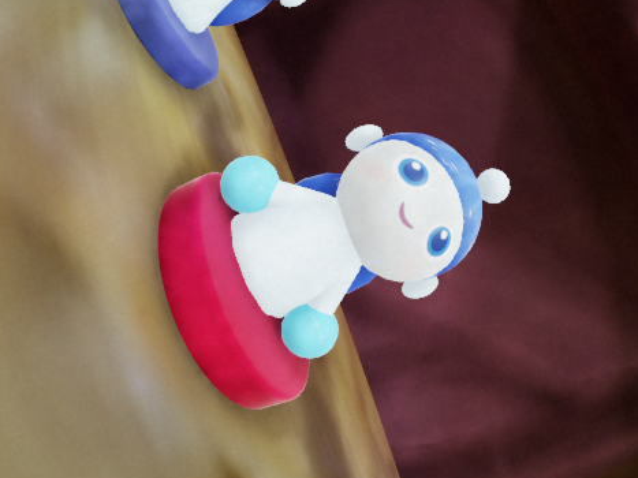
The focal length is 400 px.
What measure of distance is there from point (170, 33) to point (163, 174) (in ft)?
0.12

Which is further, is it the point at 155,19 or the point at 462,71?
the point at 462,71

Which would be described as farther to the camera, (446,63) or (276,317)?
(446,63)

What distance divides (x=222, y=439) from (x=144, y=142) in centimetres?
5.0

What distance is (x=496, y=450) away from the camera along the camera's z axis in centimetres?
22.2

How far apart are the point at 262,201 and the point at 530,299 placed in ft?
0.68

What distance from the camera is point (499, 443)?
22.0cm

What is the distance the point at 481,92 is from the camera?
0.22m

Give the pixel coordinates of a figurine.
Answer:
(246, 245)

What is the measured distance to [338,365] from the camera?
14.1cm

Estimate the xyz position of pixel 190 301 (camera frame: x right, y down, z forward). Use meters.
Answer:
(-0.018, 0.008, 0.052)

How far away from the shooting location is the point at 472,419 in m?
0.22

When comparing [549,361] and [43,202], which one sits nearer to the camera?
[43,202]

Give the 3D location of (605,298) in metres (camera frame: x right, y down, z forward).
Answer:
(0.181, 0.033, 0.203)

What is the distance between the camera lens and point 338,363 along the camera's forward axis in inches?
5.58

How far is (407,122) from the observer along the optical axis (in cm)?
22.6

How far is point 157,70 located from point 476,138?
0.624 feet

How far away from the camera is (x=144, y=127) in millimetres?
65
